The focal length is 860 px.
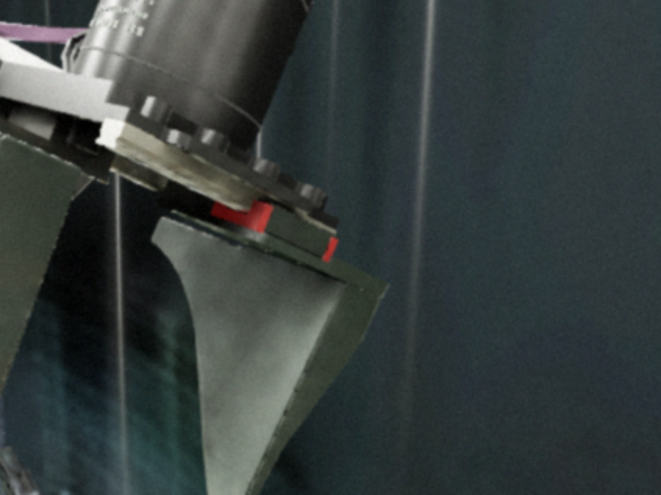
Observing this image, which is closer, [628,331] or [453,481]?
[628,331]

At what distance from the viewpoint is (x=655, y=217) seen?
1.054 m

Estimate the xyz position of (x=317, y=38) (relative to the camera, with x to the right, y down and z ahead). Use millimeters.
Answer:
(-22, -341, 1438)

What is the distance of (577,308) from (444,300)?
0.191 meters

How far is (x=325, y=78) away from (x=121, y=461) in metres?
0.909

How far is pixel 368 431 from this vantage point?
1367 mm

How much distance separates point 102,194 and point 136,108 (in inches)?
63.48

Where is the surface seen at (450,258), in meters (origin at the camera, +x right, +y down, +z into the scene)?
(0.168, 0.017, 1.234)

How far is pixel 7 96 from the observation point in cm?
24.2

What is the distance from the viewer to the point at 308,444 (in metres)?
1.430

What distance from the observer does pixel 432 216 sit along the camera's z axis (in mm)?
1263

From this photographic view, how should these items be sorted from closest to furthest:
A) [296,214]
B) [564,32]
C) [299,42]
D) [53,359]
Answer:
[296,214]
[564,32]
[299,42]
[53,359]

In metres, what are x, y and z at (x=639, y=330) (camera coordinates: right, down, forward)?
(0.369, 0.101, 1.063)

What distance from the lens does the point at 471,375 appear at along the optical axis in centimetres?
121.3

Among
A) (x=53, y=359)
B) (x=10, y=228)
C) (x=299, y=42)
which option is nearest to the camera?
(x=10, y=228)

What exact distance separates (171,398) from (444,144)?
751 millimetres

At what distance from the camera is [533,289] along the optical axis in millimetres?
1166

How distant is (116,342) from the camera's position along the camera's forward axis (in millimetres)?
1750

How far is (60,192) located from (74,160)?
59 millimetres

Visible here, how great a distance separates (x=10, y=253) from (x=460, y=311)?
1.078 meters

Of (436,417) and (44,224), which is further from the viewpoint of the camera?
(436,417)

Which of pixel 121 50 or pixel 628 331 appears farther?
pixel 628 331

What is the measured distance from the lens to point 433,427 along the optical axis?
125.1cm
